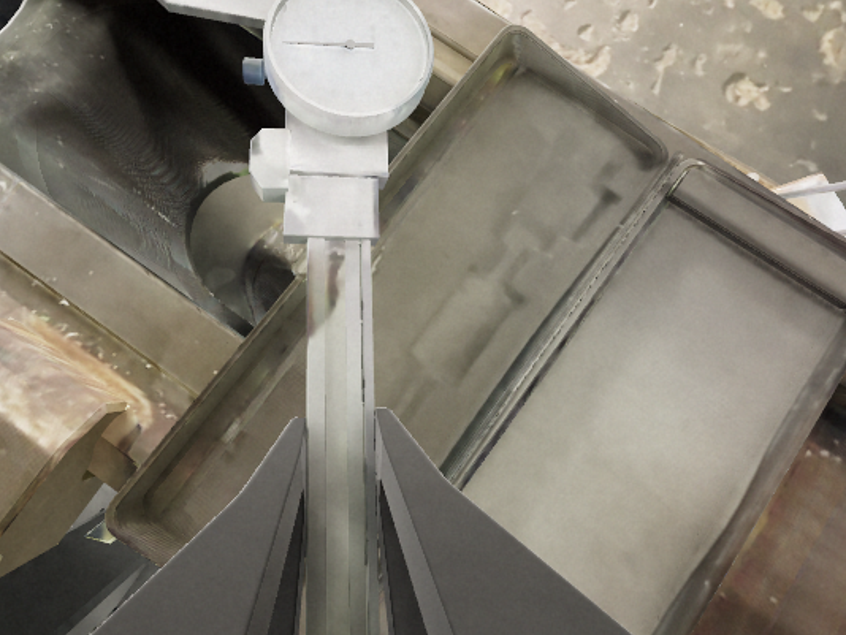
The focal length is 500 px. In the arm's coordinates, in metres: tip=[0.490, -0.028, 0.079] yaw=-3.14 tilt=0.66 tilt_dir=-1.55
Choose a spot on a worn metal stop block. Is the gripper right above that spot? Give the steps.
Worn metal stop block: at (15, 436)
Going straight down, the gripper lands at: (341, 406)
Offset right in the picture: about -0.140 m
Offset up in the picture: about -0.010 m
Picture right, in the arm's axes = (cos(yaw), sin(yaw)) = (cos(-3.14), sin(-3.14)) = (-1.000, -0.002)
Picture up, in the arm's axes = (-sin(yaw), cos(yaw)) = (0.002, -1.000)
Move = offset right * picture right + offset up * picture up = -0.140 * (-1.000, -0.002) + (-0.010) * (0.002, -1.000) = (0.140, 0.010) m
Target = tip + move = (0.490, -0.028) + (0.140, 0.010) = (0.630, -0.018) m
Length of the move = sqrt(0.140^2 + 0.010^2) = 0.140 m
Lined up (within 0.02 m)? 0.140 >= 0.02, so no
